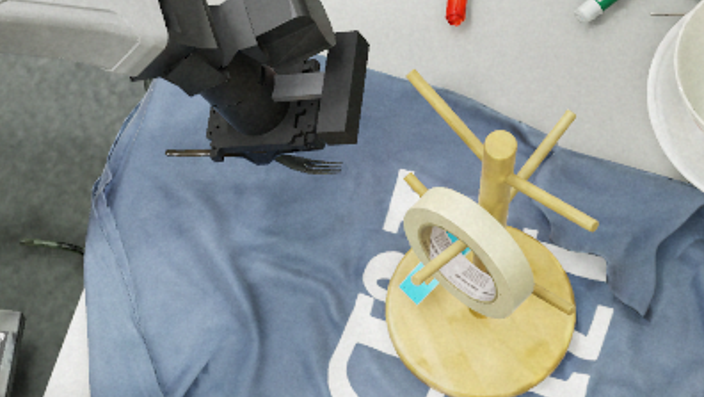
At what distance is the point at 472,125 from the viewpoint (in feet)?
5.558

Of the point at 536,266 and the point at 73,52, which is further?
the point at 536,266

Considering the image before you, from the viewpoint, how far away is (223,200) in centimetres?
166.9

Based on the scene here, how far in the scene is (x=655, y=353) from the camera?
63.06 inches

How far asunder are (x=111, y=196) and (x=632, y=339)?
1.588 ft

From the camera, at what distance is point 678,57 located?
163.7cm

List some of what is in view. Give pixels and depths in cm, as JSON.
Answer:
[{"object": "masking tape", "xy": [424, 230], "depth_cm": 144.3}, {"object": "wooden mug tree", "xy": [450, 353], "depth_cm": 159.4}]

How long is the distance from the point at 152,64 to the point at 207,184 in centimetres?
30.9

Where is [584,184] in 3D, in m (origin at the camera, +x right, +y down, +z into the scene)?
(0.205, -0.013, 1.642)

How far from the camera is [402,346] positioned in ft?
5.242

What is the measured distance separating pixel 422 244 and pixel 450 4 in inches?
13.80

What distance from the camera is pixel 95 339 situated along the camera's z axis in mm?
1610

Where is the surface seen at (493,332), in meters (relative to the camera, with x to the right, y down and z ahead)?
(0.122, 0.115, 1.601)

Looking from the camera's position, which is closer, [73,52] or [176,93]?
[73,52]

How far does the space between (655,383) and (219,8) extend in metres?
0.501

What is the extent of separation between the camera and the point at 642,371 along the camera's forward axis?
1595 mm

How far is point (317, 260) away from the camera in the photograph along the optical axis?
5.384 ft

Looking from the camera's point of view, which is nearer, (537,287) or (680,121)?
(537,287)
